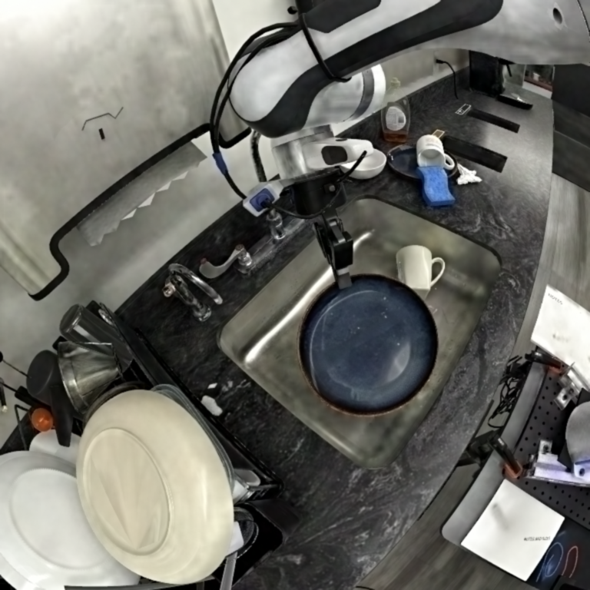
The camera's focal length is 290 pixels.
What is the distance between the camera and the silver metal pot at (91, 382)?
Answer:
11.8 inches.
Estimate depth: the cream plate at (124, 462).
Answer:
8.5 inches.
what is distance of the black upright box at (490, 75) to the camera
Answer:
40.0 inches.
